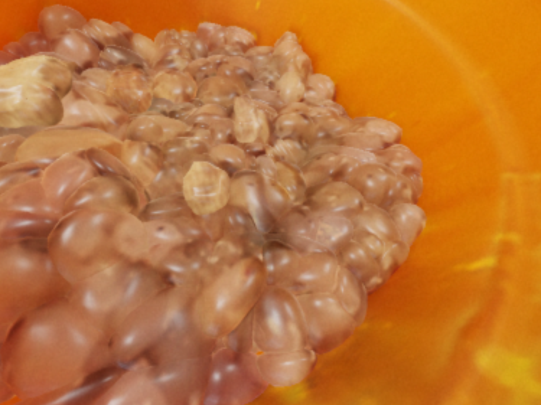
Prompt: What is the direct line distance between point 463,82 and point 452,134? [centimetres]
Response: 2.6 centimeters or so.

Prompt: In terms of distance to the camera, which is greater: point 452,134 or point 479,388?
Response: Point 452,134 sits farther back.

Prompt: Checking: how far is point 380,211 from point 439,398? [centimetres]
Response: It comes to 7.6 centimeters.

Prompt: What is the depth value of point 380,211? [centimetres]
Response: Depth: 11.5 centimeters.

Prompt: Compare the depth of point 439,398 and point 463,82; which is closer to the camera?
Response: It's point 439,398.

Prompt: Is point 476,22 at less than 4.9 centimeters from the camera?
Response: no

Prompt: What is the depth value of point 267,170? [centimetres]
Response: About 13.0 centimeters.

